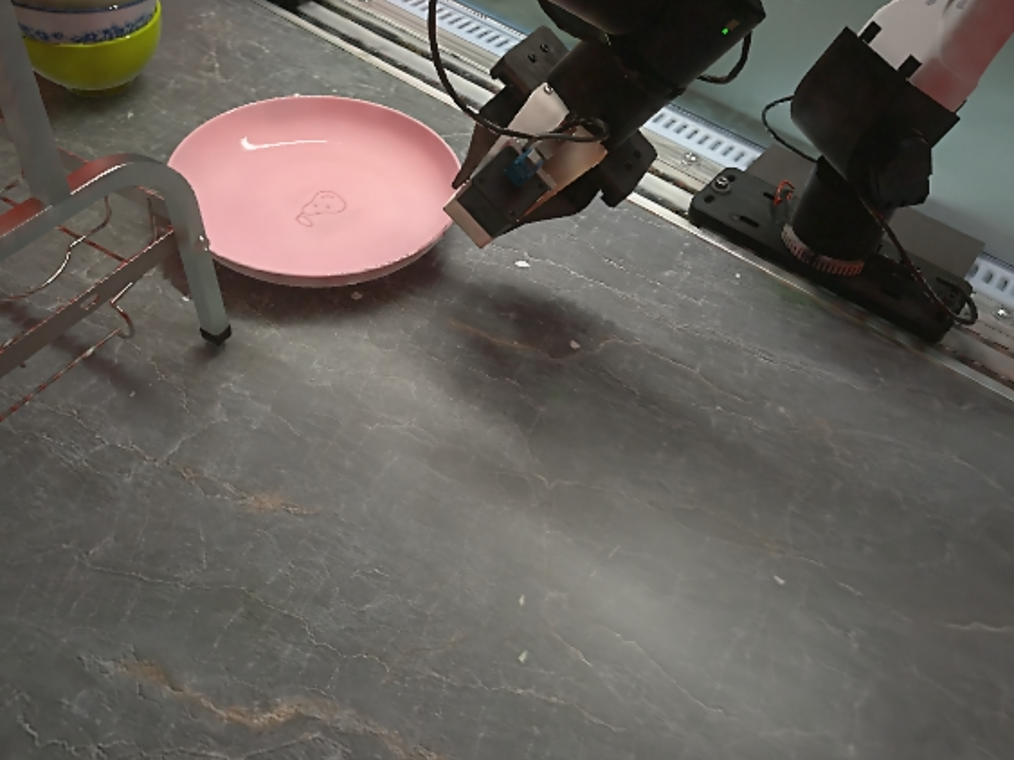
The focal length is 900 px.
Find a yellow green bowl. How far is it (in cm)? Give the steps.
Position in the image: (69, 63)
Edges: (37, 73), (160, 41)
Size in pixels = √((160 - 37)² + (73 - 41)²) = 127 px
Physical size ≈ 8.8 cm
Depth = focal length × physical size / size in pixels = 900 × 8.8 / 127 = 62.4 cm
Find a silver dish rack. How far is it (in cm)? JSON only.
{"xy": [182, 233], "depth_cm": 46.3}
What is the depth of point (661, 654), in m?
0.438
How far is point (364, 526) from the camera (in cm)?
46.6
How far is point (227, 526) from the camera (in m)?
0.457
